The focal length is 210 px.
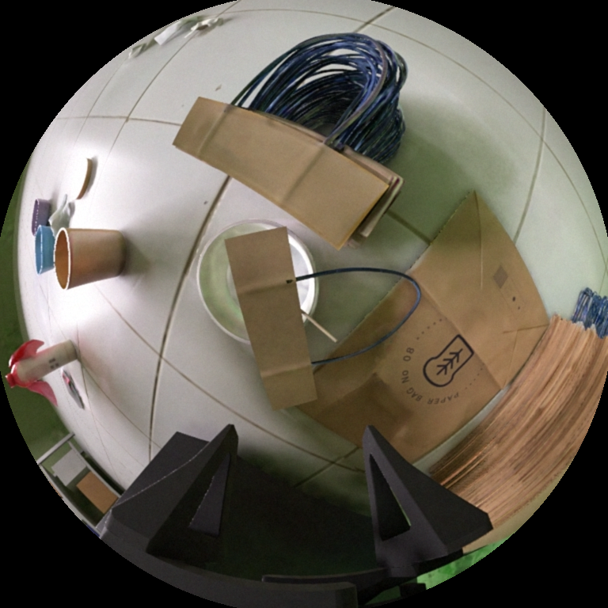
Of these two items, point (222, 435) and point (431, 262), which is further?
point (431, 262)

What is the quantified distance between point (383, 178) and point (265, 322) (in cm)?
12.8

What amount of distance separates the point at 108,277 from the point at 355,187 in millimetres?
339

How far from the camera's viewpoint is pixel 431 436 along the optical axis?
22.4 centimetres

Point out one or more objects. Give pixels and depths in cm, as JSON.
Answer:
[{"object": "peach mug", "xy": [102, 248], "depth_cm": 18.8}, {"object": "white tube", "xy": [66, 355], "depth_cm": 30.7}, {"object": "brown cardboard strip", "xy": [312, 169], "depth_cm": 10.1}, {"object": "cardboard holder", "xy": [396, 188], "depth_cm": 10.3}]

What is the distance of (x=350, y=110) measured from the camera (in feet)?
0.348

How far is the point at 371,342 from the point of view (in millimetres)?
208

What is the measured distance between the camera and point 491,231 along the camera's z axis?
0.157m

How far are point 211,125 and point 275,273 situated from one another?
121mm

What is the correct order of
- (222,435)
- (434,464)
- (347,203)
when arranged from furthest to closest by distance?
(434,464) → (347,203) → (222,435)

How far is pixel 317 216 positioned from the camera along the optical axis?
107 millimetres

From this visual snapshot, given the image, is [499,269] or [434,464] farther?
[434,464]

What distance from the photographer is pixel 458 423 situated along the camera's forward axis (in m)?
0.214

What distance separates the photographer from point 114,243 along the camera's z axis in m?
0.209

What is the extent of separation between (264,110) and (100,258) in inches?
10.36

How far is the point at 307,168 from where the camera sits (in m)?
0.100

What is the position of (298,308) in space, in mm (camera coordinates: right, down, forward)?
(-4, 3, 163)

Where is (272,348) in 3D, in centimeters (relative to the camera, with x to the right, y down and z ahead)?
(-2.5, 3.6, 17.0)
